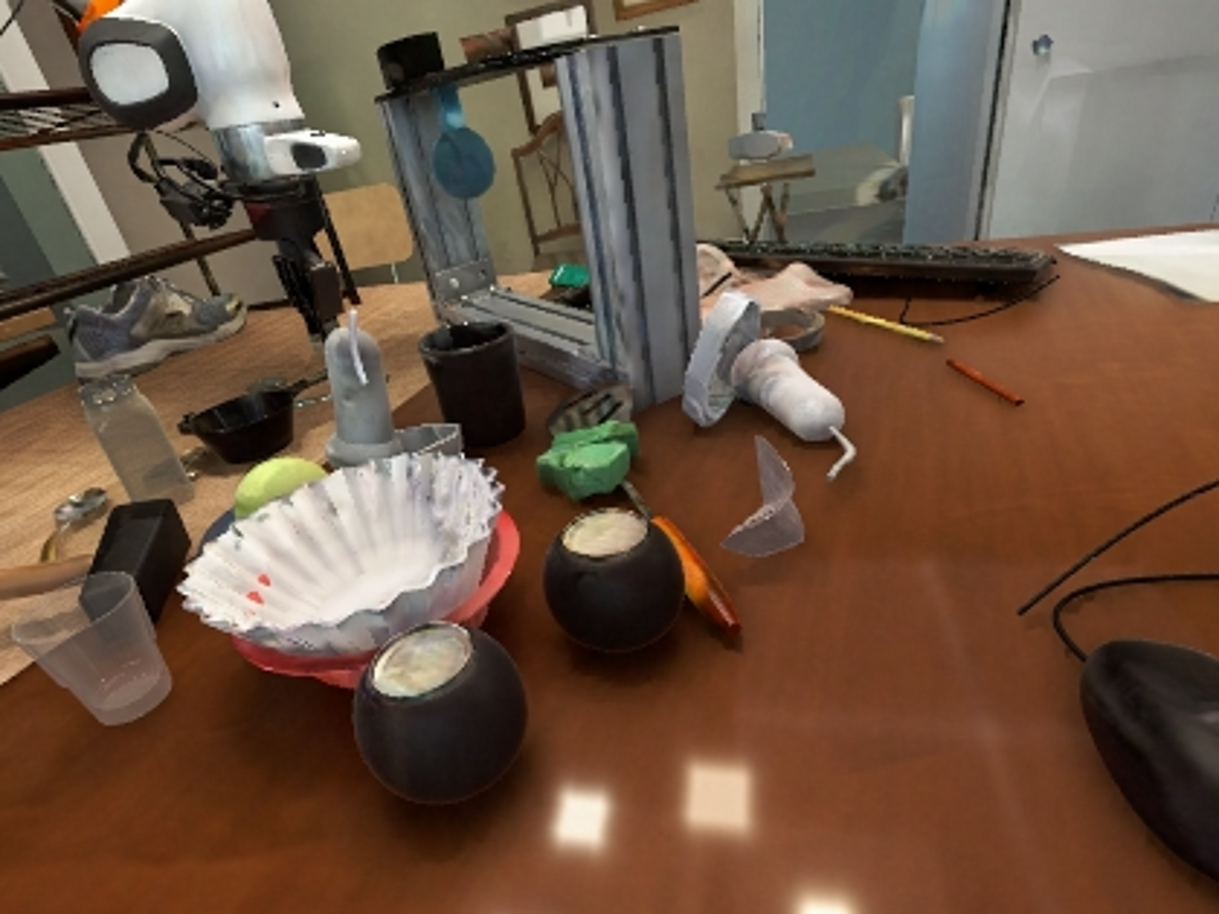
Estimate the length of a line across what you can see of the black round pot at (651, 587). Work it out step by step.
Real span ≈ 6.6 cm
Edges: (546, 600), (684, 575)
Apparent span = √((684 - 546)² + (600 - 575)²) = 140 px
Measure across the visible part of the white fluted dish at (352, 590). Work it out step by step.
Real span ≈ 13.9 cm
Edges: (209, 624), (501, 493)
Apparent span = √((501 - 209)² + (624 - 493)²) = 320 px
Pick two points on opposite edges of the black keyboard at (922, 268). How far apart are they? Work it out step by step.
Real span ≈ 30.8 cm
Edges: (734, 263), (1041, 272)
Apparent span = √((1041 - 734)² + (272 - 263)²) = 307 px
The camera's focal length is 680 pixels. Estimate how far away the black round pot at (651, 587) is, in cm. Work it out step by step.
Distance from the camera = focal length × real span / apparent span = 680 × 6.6 / 140 = 32.1 cm
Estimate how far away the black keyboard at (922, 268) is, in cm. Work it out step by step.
Distance from the camera = focal length × real span / apparent span = 680 × 30.8 / 307 = 68.2 cm
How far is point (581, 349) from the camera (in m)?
0.60
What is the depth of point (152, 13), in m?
0.59
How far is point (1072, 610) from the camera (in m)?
0.31
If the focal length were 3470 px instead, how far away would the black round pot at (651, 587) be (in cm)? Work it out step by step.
Distance from the camera = focal length × real span / apparent span = 3470 × 6.6 / 140 = 163.6 cm
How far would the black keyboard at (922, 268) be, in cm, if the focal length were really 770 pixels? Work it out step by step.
Distance from the camera = focal length × real span / apparent span = 770 × 30.8 / 307 = 77.3 cm
